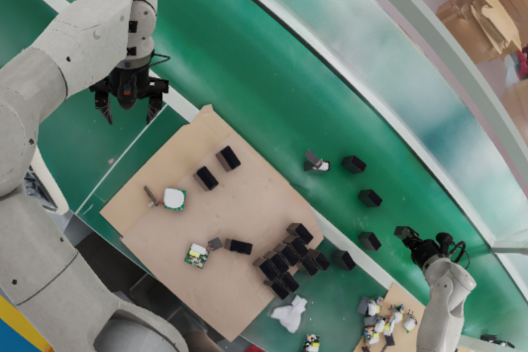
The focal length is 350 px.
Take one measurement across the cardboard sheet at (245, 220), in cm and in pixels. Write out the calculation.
True span ≈ 40.6 cm
Endpoints: (173, 293), (286, 180)
Span in pixels = √((286 - 173)² + (293 - 180)²) = 160 px
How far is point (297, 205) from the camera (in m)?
0.919
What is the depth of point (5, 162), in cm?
25.4
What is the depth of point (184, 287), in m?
0.800
